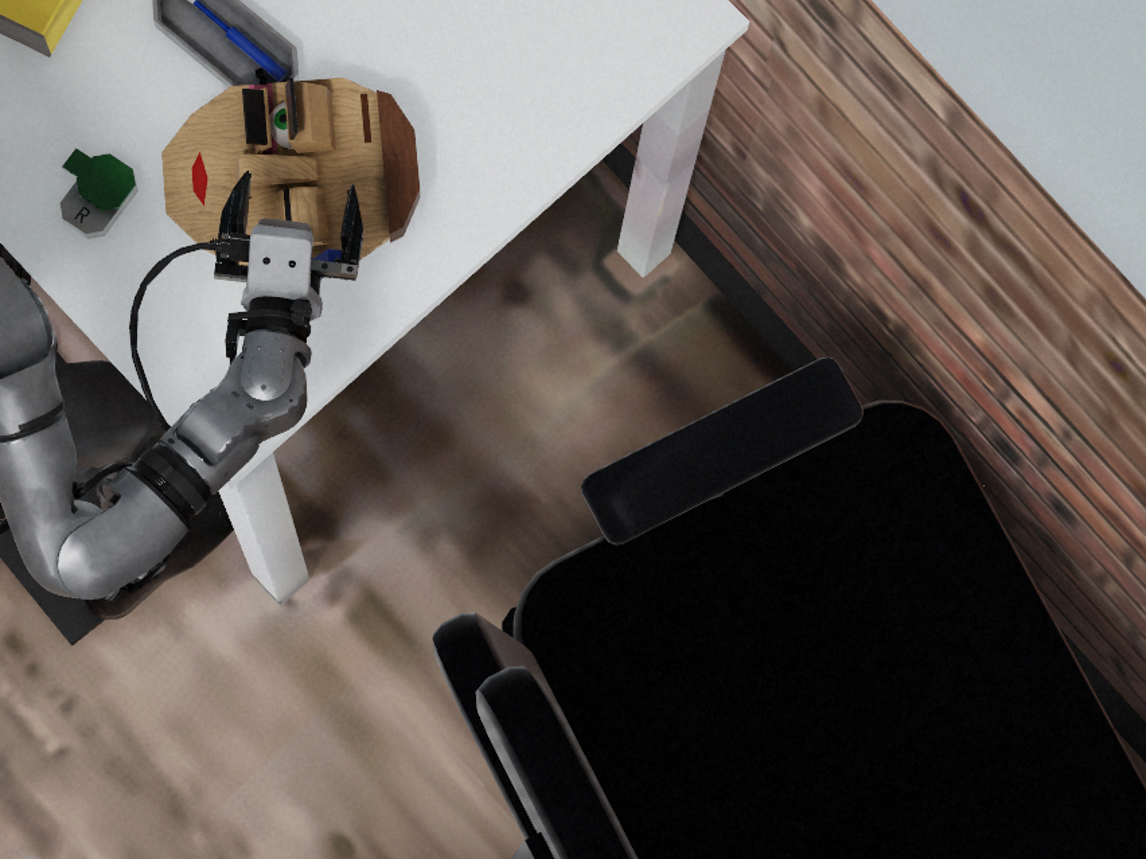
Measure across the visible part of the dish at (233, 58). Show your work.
Physical span ≈ 6.5 cm
Opposite edges: (201, 65), (249, 8)
Span in pixels = √((249 − 201)² + (65 − 8)²) = 75 px
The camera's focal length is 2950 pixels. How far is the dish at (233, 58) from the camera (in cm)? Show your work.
Depth = focal length × physical span ÷ span in pixels = 2950 × 6.5 ÷ 75 = 255.7 cm
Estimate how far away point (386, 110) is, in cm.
249.8
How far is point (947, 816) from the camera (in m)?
2.743
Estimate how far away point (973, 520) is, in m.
2.812
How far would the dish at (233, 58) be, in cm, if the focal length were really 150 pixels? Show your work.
Depth = focal length × physical span ÷ span in pixels = 150 × 6.5 ÷ 75 = 13.0 cm
